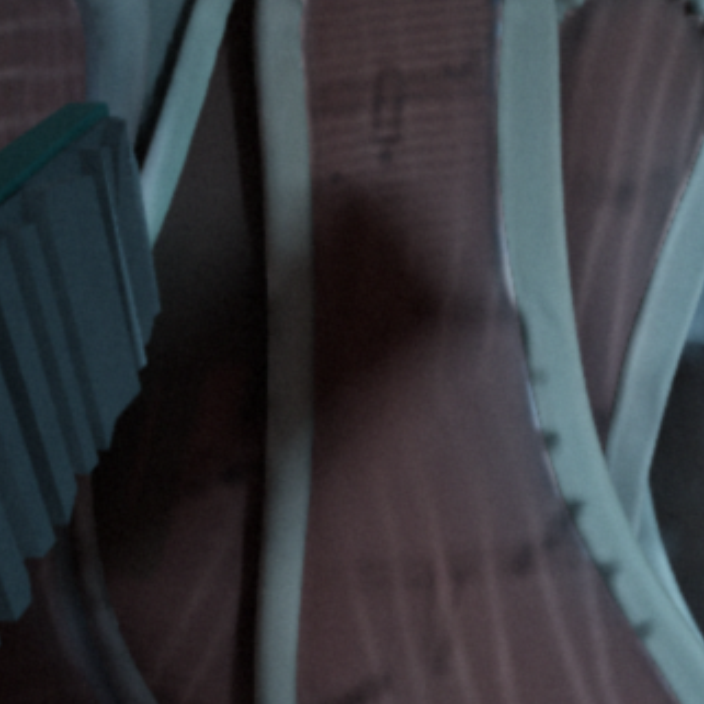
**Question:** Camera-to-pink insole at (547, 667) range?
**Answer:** Around 13.1 centimeters.

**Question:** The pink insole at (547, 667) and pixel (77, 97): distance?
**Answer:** Around 12.3 centimeters.

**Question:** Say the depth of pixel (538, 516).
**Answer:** Around 12.9 centimeters.

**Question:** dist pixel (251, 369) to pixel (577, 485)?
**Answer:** Around 5.8 centimeters.

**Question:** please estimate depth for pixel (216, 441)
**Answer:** Around 14.0 centimeters.

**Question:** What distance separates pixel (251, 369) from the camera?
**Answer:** Around 14.1 centimeters.

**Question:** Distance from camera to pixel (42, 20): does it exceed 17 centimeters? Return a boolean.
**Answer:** False

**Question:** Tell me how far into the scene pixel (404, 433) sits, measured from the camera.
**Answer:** Around 13.0 centimeters.

